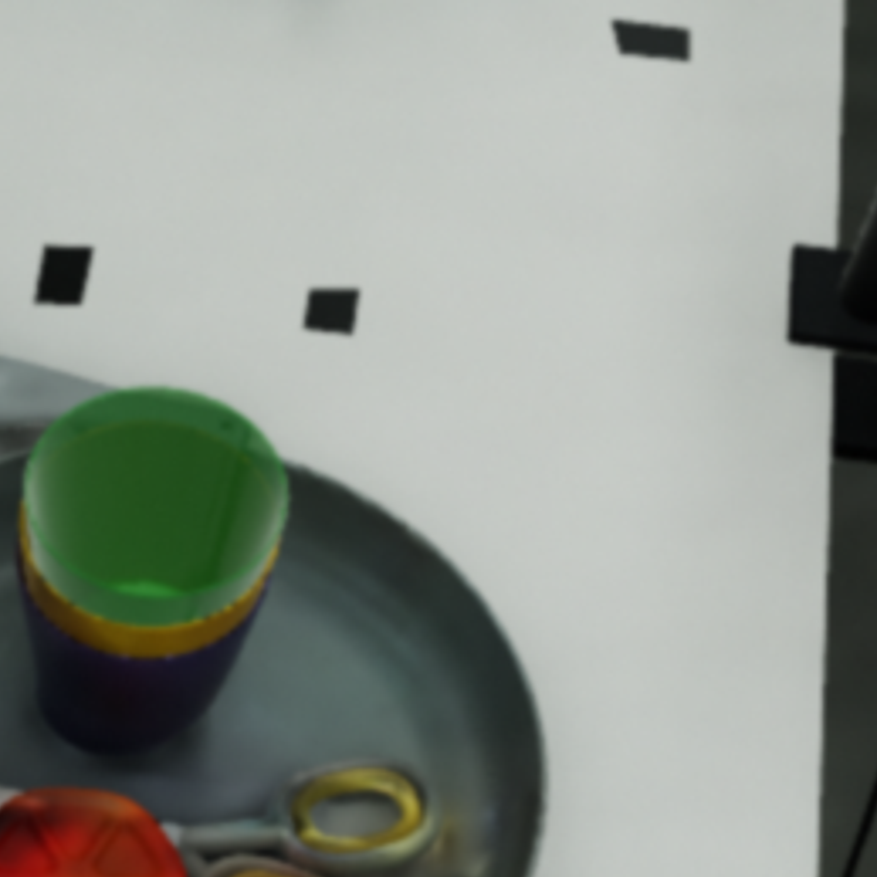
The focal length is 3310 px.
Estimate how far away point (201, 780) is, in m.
1.066
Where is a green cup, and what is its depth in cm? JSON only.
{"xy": [130, 550], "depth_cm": 105.4}
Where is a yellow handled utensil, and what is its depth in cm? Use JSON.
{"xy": [309, 865], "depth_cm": 104.4}
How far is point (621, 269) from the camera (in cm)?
121.4
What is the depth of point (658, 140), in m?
1.250
